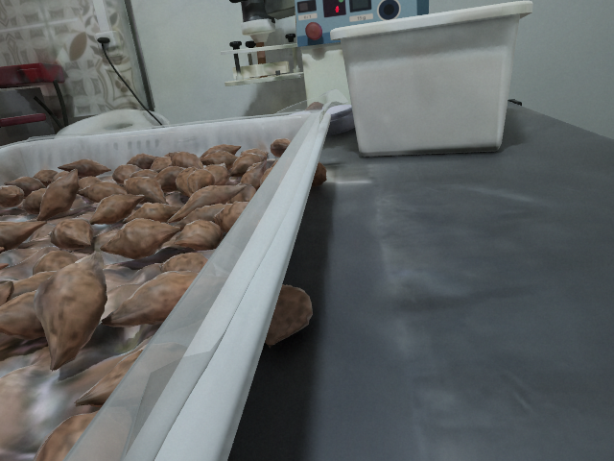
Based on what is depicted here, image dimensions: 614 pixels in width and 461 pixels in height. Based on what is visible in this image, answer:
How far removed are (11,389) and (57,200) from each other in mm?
253

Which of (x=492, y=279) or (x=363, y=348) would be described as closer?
(x=363, y=348)

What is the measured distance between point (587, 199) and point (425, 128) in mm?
230

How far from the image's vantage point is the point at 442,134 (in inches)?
21.38

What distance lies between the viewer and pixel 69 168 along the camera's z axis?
495mm

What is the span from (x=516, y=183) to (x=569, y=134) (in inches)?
9.41

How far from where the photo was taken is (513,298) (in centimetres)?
23.3

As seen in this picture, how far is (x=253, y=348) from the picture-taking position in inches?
3.94

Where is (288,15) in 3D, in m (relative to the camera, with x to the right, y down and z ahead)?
(-0.058, -0.661, 1.368)

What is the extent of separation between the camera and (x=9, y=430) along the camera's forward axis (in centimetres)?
15.0

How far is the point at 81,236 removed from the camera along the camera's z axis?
0.969ft

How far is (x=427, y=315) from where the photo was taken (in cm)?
22.7

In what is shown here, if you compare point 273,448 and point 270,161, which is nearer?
point 273,448

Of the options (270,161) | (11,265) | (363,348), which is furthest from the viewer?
(270,161)

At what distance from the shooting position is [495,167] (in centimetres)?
47.4

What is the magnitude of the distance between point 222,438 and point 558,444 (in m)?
0.127

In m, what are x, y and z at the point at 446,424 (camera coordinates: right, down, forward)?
(0.051, 0.070, 0.161)
